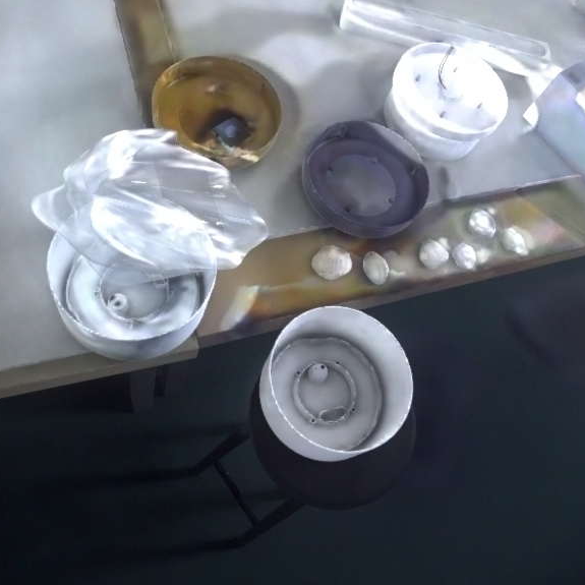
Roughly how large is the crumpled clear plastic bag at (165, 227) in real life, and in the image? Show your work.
Actual span ≈ 16.9 cm
Opposite edges: (88, 150), (208, 270)
Span in pixels = √((208 − 88)² + (270 − 150)²) = 170 px
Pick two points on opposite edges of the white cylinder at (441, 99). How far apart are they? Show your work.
Actual span ≈ 16.2 cm
Opposite edges: (398, 61), (484, 137)
Span in pixels = √((484 − 398)² + (137 − 61)²) = 115 px
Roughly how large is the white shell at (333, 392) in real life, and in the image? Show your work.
Actual span ≈ 18.5 cm
Opposite edges: (302, 455), (372, 317)
Span in pixels = √((372 − 302)² + (455 − 317)²) = 155 px
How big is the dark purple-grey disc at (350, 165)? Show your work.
Actual span ≈ 17.6 cm
Opposite edges: (318, 133), (408, 223)
Span in pixels = √((408 − 318)² + (223 − 133)²) = 127 px
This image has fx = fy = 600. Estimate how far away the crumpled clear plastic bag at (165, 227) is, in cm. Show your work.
Distance from the camera = focal length × actual span ÷ span in pixels = 600 × 16.9 ÷ 170 = 59.6 cm
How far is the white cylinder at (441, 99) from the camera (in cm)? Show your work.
Distance from the camera = focal length × actual span ÷ span in pixels = 600 × 16.2 ÷ 115 = 84.5 cm
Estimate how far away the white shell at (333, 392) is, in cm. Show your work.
Distance from the camera = focal length × actual span ÷ span in pixels = 600 × 18.5 ÷ 155 = 71.6 cm
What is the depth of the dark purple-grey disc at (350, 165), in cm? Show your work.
Distance from the camera = focal length × actual span ÷ span in pixels = 600 × 17.6 ÷ 127 = 83.1 cm
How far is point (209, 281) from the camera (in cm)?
68.9
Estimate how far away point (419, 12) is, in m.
0.975
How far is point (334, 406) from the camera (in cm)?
75.9
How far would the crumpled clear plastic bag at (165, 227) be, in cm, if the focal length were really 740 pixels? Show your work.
Distance from the camera = focal length × actual span ÷ span in pixels = 740 × 16.9 ÷ 170 = 73.6 cm
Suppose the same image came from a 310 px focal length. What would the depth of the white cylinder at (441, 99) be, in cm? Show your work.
Distance from the camera = focal length × actual span ÷ span in pixels = 310 × 16.2 ÷ 115 = 43.7 cm
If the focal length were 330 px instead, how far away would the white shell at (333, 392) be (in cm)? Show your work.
Distance from the camera = focal length × actual span ÷ span in pixels = 330 × 18.5 ÷ 155 = 39.4 cm
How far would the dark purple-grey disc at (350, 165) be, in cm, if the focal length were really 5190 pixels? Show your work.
Distance from the camera = focal length × actual span ÷ span in pixels = 5190 × 17.6 ÷ 127 = 719.2 cm
